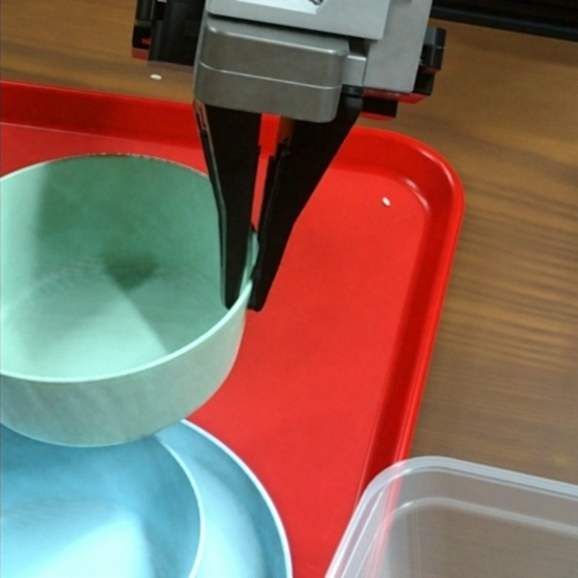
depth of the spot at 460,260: 73.4cm.
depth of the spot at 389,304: 70.8cm.
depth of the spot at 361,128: 77.1cm.
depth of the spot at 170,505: 59.3cm.
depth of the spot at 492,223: 75.1cm.
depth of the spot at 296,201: 53.1cm.
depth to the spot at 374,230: 74.2cm.
